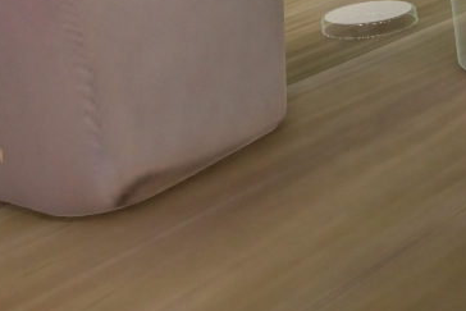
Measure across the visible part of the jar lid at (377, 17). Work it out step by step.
Actual span ~ 6.9 cm
Edges: (321, 26), (417, 12)
Span in the image = sqrt((417 - 321)**2 + (26 - 12)**2) = 97 px
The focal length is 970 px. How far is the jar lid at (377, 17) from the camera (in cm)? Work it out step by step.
Distance = focal length * actual span / span in the image = 970 * 6.9 / 97 = 69.0 cm
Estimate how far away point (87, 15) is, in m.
0.439
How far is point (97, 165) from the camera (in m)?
0.458
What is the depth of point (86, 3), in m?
0.437
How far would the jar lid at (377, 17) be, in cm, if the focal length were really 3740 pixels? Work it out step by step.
Distance = focal length * actual span / span in the image = 3740 * 6.9 / 97 = 266.0 cm
